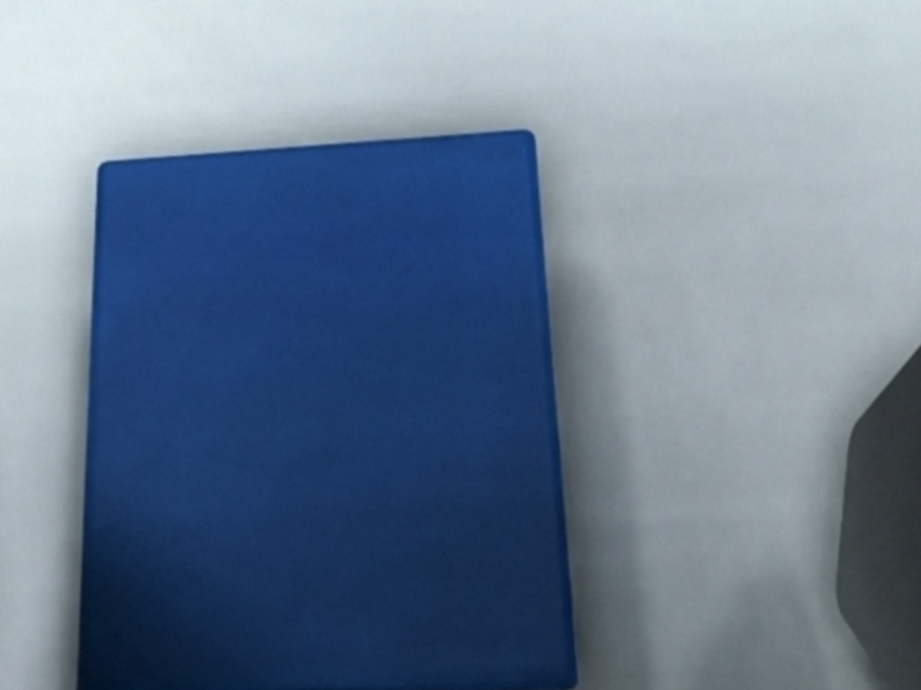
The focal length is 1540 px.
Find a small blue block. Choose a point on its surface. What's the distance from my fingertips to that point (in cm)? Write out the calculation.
Where the fingertips would meet: pixel (402, 510), depth ≈ 9.2 cm
Small blue block: pixel (327, 493), depth ≈ 9.1 cm
Forward = object depth - fingertip depth = 9.1 - 9.2 = -0.1 cm
Right of the fingertips ≈ -0.4 cm
Down from the fingertips ≈ -0.1 cm
Distance = sqrt(forward^2 + right^2 + down^2) = sqrt((-0.1)^2 + (-0.4)^2 + (-0.1)^2) = 0.4 cm
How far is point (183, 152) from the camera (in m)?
0.12
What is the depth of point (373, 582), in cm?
8.8
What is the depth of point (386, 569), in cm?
8.8
